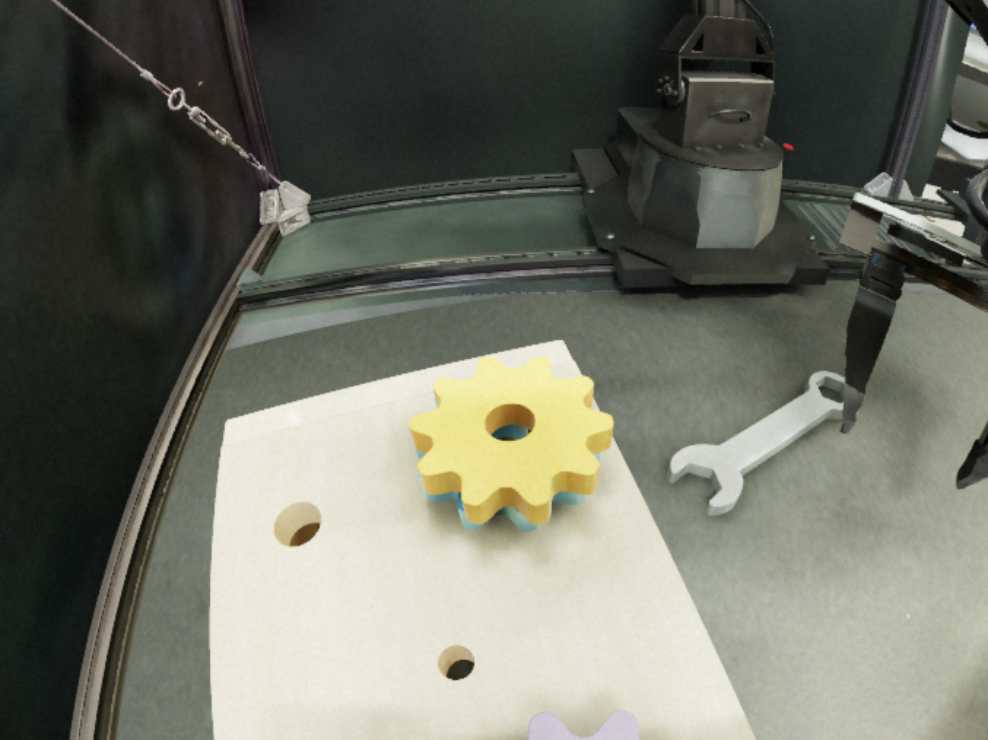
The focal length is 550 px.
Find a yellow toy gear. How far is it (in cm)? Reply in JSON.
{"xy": [561, 432], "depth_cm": 14.1}
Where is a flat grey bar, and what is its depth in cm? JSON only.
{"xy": [728, 467], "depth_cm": 30.2}
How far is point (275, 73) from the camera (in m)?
0.414
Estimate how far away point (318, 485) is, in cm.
15.3
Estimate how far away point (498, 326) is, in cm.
40.1
